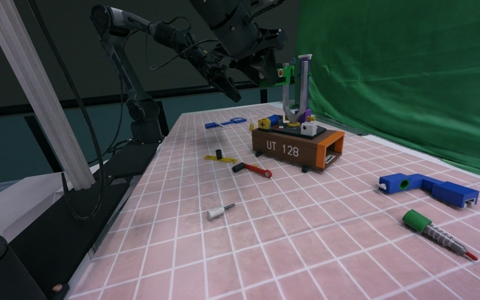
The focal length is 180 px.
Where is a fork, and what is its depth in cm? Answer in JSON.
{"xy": [294, 124], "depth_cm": 45.6}
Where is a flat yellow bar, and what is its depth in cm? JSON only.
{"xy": [218, 157], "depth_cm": 50.4}
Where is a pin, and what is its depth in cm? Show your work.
Pixel: (212, 211)
Opposite edges: (207, 215), (234, 204)
Apparent span = sqrt((234 - 207)**2 + (215 - 204)**2) = 29 px
True span ~ 5.2 cm
Depth = focal length * true span / apparent span = 180 * 5.2 / 29 = 32.3 cm
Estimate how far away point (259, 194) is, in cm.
35.4
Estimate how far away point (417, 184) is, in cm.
32.3
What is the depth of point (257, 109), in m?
1.145
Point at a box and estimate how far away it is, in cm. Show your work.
Pixel: (303, 156)
Opposite edges: (252, 150), (342, 151)
Apparent span = sqrt((342 - 252)**2 + (151 - 150)**2) = 90 px
True span ~ 22.6 cm
Depth = focal length * true span / apparent span = 180 * 22.6 / 90 = 45.2 cm
